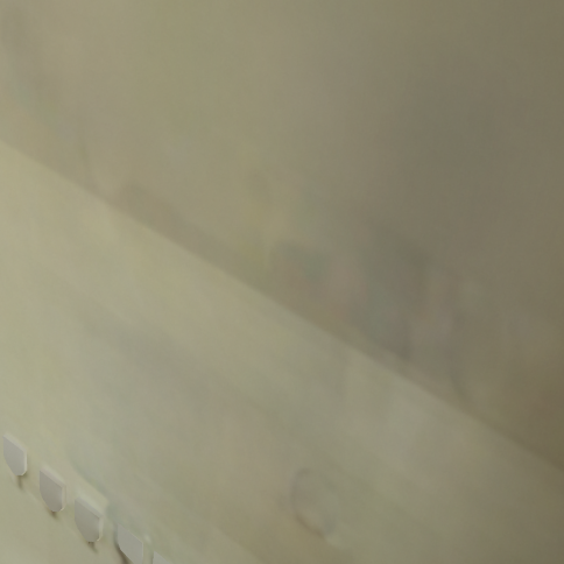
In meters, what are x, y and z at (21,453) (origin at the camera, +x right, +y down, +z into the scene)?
(-0.188, 0.124, 0.700)

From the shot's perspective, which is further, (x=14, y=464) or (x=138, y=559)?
(x=14, y=464)

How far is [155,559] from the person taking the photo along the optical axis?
640mm

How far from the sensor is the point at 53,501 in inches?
27.38

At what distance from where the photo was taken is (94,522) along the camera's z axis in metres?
0.667

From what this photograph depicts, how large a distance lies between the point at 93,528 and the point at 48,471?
5.4 centimetres

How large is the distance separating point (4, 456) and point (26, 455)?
0.029m

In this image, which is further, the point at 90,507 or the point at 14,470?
the point at 14,470

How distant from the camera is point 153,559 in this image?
2.107 ft

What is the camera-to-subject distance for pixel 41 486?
2.289 ft

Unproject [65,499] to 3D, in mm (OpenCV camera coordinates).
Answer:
(-153, 154, 689)

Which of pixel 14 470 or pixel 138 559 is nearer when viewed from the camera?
pixel 138 559

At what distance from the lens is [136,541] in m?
0.646

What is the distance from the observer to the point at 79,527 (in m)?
0.683

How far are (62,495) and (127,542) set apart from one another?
0.063m

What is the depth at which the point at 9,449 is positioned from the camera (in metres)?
0.709

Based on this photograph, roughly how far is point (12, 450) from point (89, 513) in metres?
0.085

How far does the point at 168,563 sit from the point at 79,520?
84 mm

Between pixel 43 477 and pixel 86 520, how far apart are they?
4.6 centimetres

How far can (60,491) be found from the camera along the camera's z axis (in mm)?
682

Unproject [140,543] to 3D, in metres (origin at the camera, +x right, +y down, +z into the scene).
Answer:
(-0.094, 0.173, 0.644)
